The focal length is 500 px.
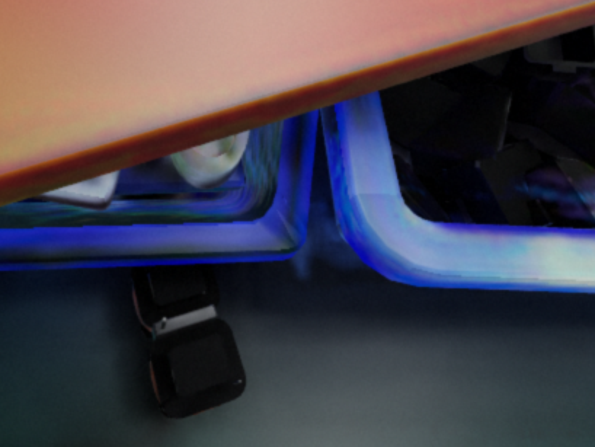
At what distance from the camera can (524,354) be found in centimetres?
25.5

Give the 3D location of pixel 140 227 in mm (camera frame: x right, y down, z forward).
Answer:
(-48, 0, 149)

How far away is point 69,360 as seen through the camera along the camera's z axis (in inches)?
7.83

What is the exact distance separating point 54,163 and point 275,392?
16.9 centimetres

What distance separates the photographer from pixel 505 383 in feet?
0.814

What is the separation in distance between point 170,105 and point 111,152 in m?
0.011

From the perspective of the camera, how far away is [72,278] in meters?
0.207

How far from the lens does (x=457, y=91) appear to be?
0.777 ft

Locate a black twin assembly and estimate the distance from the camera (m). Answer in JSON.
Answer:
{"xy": [178, 299], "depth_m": 0.180}

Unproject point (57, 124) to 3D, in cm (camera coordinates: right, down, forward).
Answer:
(-3.5, -1.4, 6.7)

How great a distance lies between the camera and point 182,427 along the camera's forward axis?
20.6cm

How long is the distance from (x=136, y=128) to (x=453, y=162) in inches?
7.10

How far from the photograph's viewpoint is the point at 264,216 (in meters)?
0.161

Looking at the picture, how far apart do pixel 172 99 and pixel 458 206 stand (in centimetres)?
17.5

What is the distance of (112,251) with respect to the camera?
144mm
